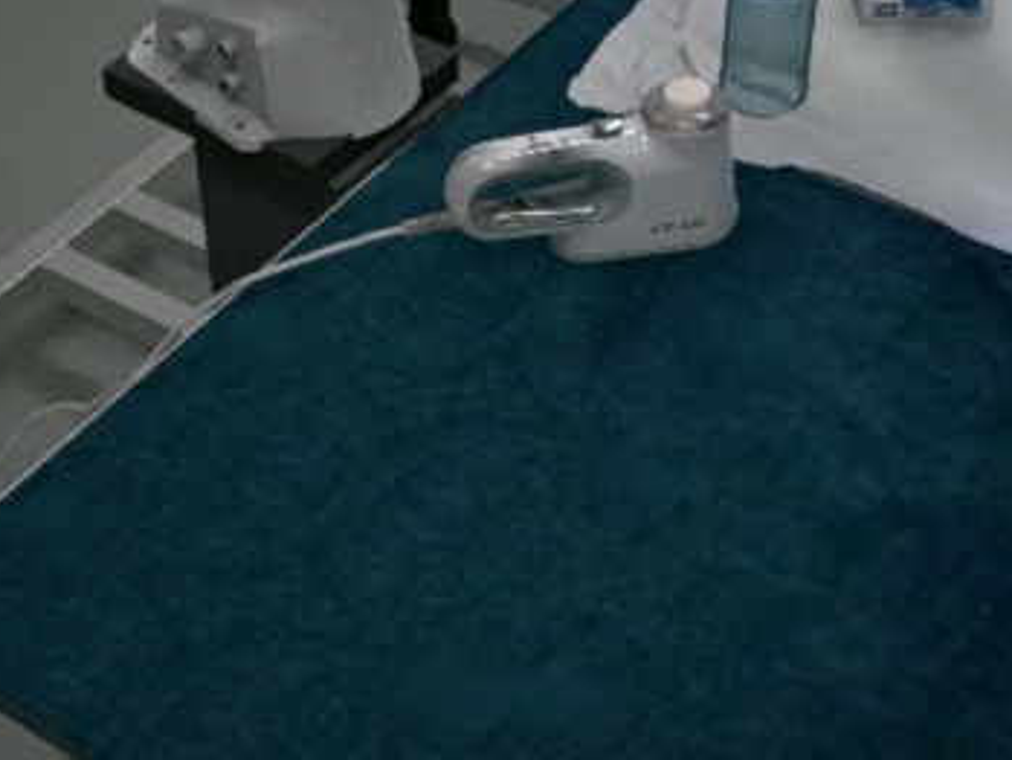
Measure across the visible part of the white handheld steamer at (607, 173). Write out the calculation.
Physical size ~ 19.1 cm
Endpoints: (444, 196), (733, 157)
Size in pixels = sqrt((733 - 444)**2 + (196 - 157)**2) = 292 px
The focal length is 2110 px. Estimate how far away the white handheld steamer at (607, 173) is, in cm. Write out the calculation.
Distance from the camera = focal length * physical size / size in pixels = 2110 * 19.1 / 292 = 138.0 cm
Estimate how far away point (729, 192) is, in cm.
139.5
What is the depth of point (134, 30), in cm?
293.4
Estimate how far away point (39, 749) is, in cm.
200.0
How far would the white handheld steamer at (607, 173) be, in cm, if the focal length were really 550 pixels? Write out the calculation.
Distance from the camera = focal length * physical size / size in pixels = 550 * 19.1 / 292 = 36.0 cm
